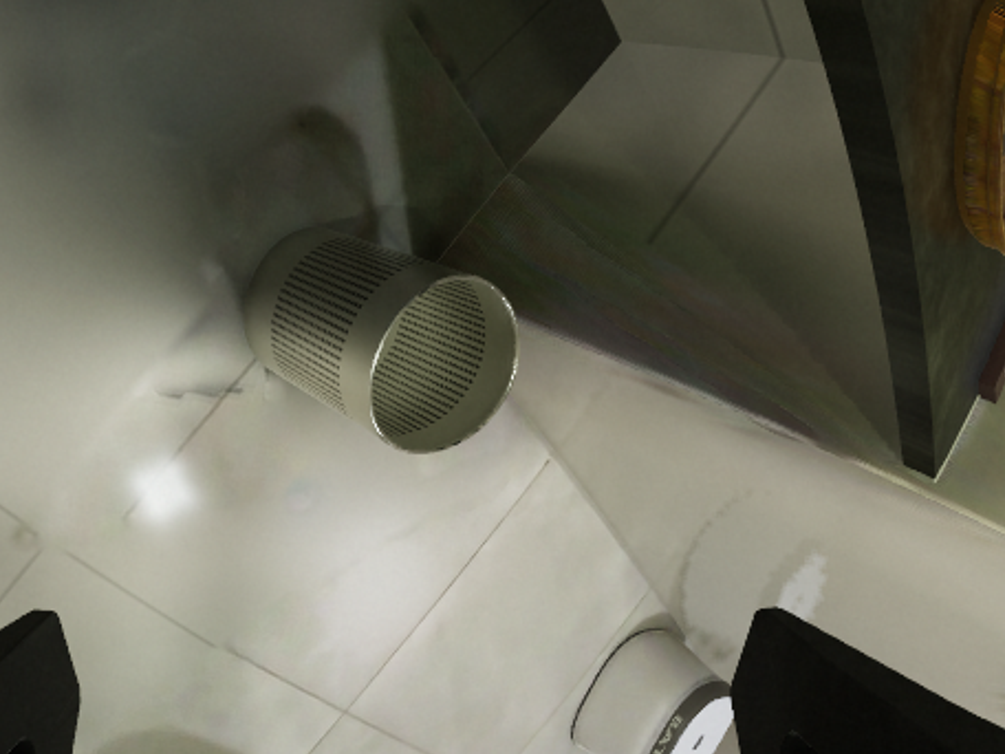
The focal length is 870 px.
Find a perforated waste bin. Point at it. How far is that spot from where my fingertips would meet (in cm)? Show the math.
Where the fingertips would meet: pixel (409, 660), depth ≈ 9.4 cm
Perforated waste bin: pixel (439, 367), depth ≈ 104.9 cm
Forward = object depth - fingertip depth = 104.9 - 9.4 = 95.5 cm
Right of the fingertips ≈ 6.8 cm
Down from the fingertips ≈ -9.4 cm
Total distance = sqrt(forward^2 + right^2 + down^2) = sqrt(95.5^2 + 6.8^2 + (-9.4)^2) = 96.2 cm
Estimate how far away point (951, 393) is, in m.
0.607
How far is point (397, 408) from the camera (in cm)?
103.4
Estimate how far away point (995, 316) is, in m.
0.630
